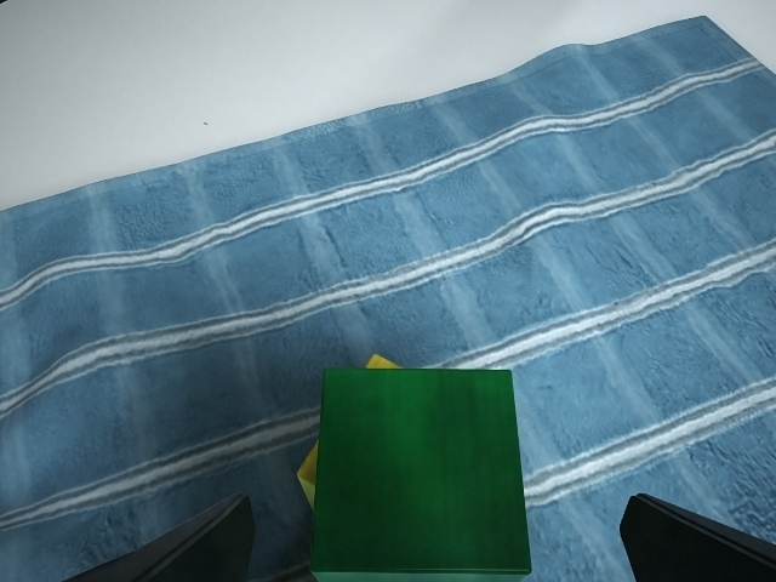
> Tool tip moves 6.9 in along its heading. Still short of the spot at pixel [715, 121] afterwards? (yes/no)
yes
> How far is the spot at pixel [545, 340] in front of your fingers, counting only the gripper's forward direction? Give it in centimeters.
13.8 cm
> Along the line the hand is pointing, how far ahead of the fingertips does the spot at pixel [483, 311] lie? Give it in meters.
0.155 m
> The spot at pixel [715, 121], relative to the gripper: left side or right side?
right
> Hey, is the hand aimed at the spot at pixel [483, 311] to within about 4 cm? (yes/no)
no
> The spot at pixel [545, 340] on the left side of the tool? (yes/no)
no
